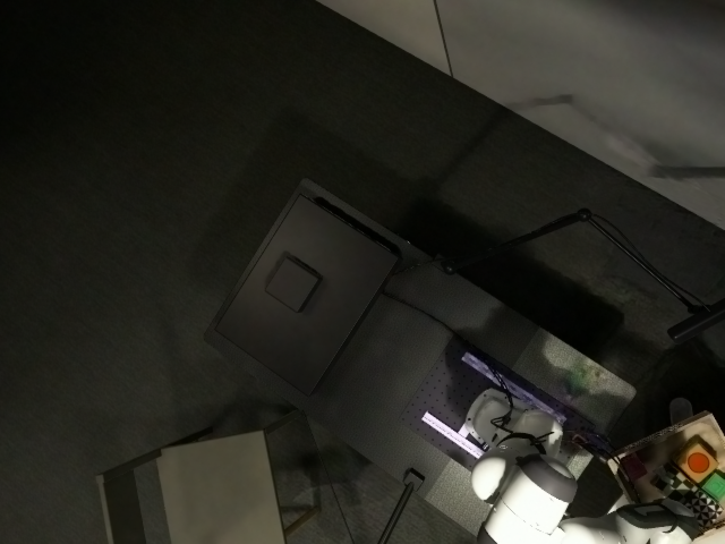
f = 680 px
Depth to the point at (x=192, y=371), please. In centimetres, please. 292
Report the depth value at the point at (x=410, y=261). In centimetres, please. 199
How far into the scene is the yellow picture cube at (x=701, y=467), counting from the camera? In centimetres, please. 176
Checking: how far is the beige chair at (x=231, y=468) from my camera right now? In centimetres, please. 240
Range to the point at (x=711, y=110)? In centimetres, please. 163
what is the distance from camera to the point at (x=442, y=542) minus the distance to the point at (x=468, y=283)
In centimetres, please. 74
